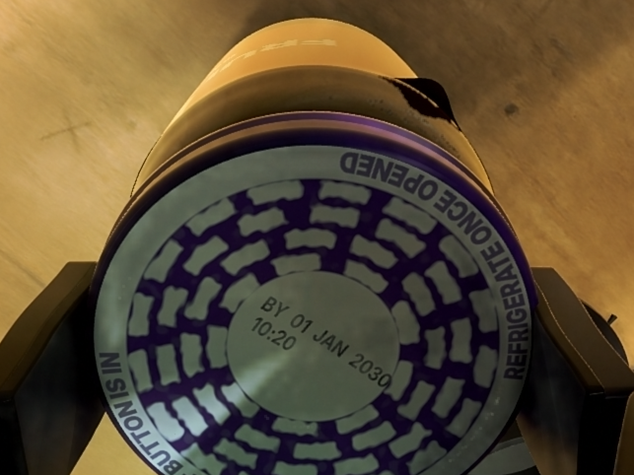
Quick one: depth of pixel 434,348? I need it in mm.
About 100 mm from the camera.
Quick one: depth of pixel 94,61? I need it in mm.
About 221 mm from the camera.
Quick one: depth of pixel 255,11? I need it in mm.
About 216 mm from the camera.
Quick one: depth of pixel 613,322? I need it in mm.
About 263 mm from the camera.
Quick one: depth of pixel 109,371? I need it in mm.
About 100 mm from the camera.
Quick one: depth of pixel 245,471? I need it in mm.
About 107 mm from the camera.
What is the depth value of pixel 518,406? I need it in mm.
I'd say 103 mm.
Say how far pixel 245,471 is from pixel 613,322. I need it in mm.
Close to 199 mm.
